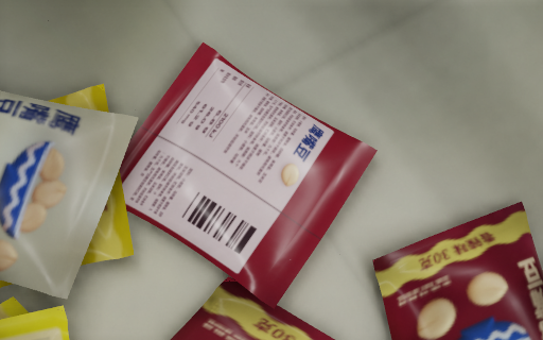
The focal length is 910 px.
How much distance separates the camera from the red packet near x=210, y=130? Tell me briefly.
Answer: Around 0.486 metres.
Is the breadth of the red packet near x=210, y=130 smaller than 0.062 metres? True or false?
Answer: False
